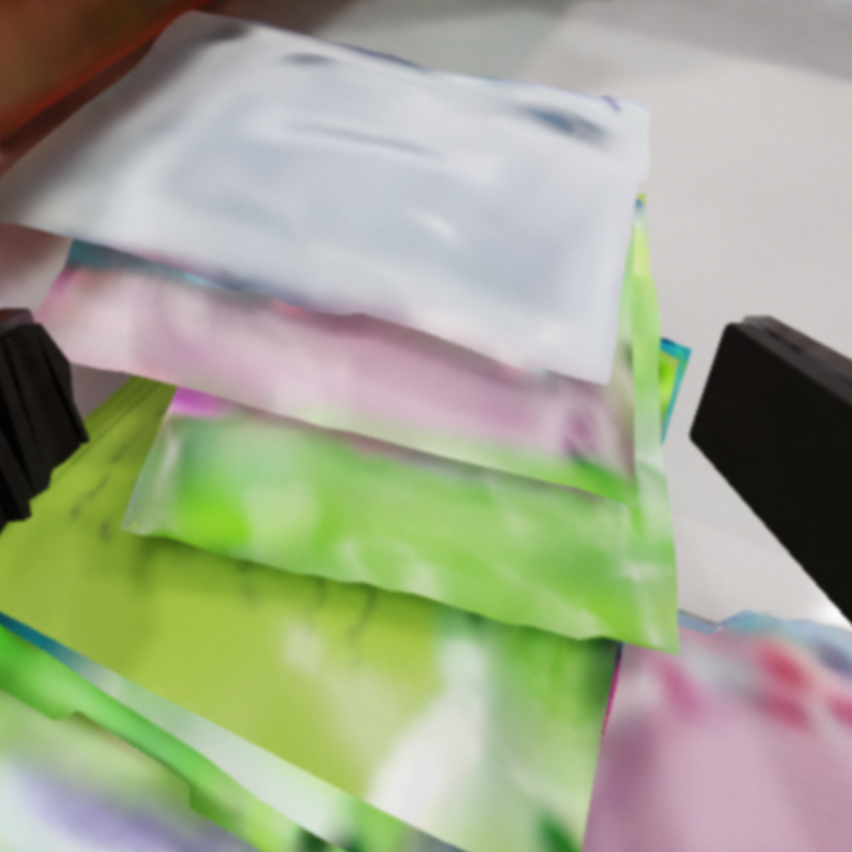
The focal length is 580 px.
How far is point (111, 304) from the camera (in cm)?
10.0
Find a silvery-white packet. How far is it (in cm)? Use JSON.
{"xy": [385, 169], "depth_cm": 9.8}
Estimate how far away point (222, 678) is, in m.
0.08
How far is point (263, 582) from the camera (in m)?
0.09
